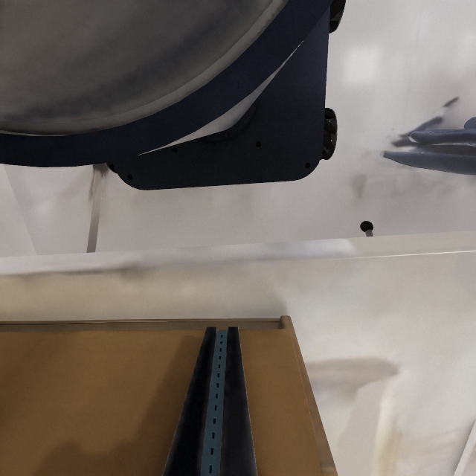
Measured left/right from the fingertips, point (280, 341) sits 1.2 in to the right.
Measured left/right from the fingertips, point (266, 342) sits 0.9 in to the right.
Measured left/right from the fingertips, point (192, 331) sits 0.7 in to the left.
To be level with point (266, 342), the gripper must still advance 0.7 in.
